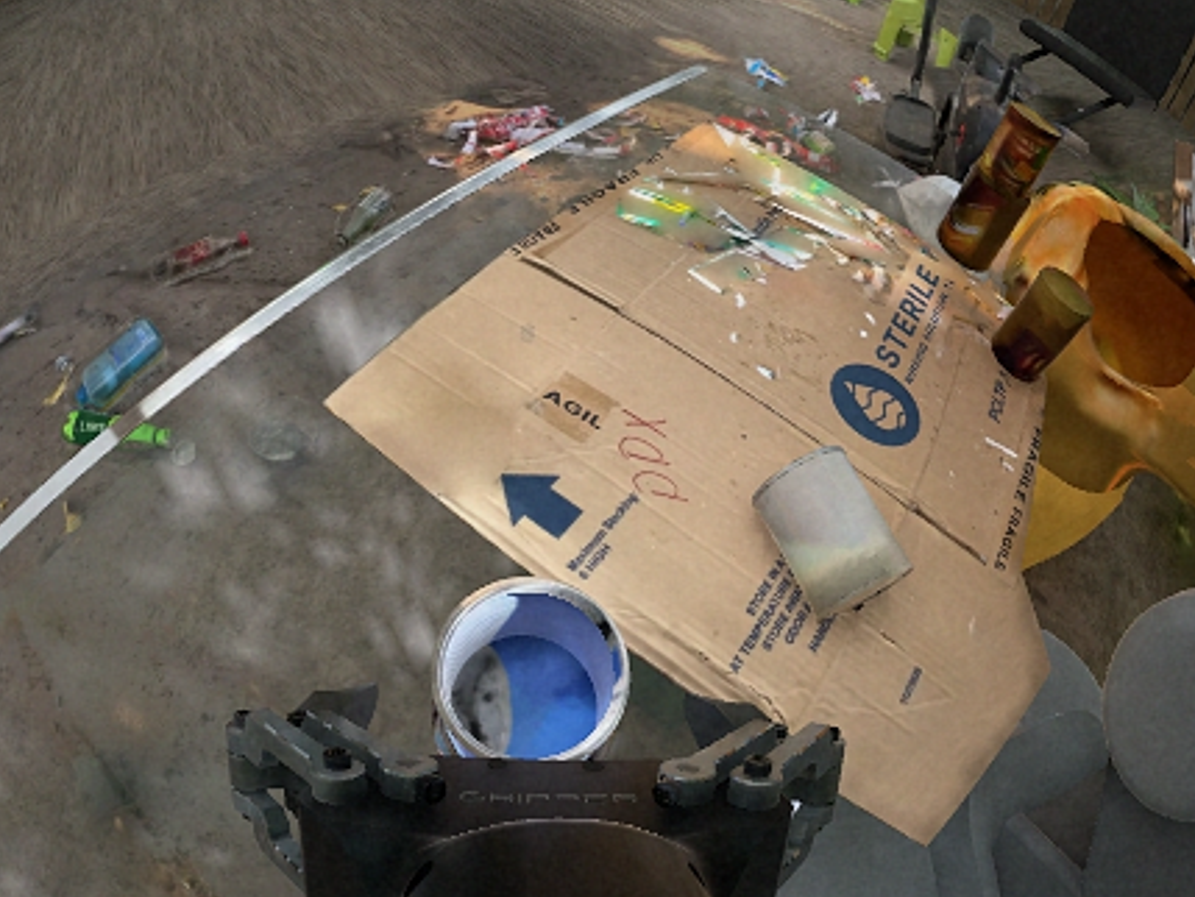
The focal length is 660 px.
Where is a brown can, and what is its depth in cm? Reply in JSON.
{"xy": [1032, 344], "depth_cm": 50.0}
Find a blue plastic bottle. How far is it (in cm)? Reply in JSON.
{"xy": [93, 377], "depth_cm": 99.9}
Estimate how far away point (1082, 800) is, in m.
0.385
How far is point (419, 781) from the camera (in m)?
0.108
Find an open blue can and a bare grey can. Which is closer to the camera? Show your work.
Open blue can: pixel (547, 658), depth ≈ 28.0 cm
Bare grey can: pixel (809, 536), depth ≈ 37.9 cm
Compare the depths: 28.0 < 37.9
Closer to the camera: open blue can
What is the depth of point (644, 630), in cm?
39.2
